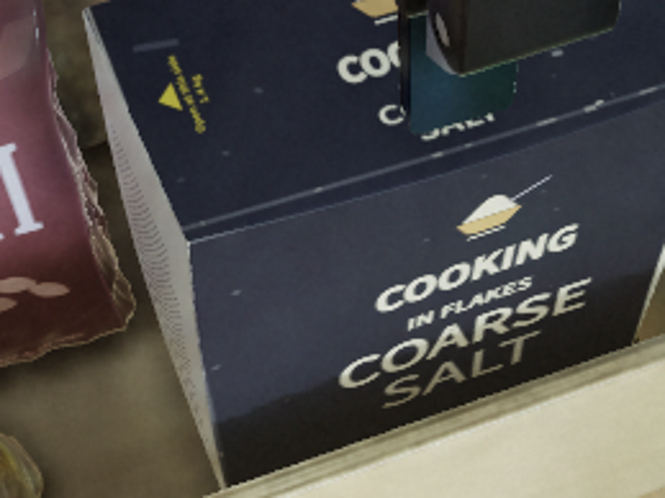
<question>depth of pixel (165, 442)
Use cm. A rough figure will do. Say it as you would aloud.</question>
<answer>forty-three centimetres</answer>
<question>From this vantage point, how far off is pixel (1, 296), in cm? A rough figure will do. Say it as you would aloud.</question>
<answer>forty centimetres</answer>
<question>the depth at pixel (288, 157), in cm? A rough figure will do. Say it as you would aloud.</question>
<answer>twenty-eight centimetres</answer>
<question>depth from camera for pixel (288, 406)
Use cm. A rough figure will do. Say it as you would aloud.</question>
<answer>thirty-five centimetres</answer>
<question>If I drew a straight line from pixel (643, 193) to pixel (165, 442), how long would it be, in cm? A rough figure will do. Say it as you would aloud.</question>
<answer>nineteen centimetres</answer>
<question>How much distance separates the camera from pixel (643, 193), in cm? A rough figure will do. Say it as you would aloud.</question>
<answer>thirty-two centimetres</answer>
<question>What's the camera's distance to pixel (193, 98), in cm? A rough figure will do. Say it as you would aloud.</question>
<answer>twenty-nine centimetres</answer>
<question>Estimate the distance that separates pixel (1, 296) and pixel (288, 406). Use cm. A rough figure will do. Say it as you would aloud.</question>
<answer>eleven centimetres</answer>
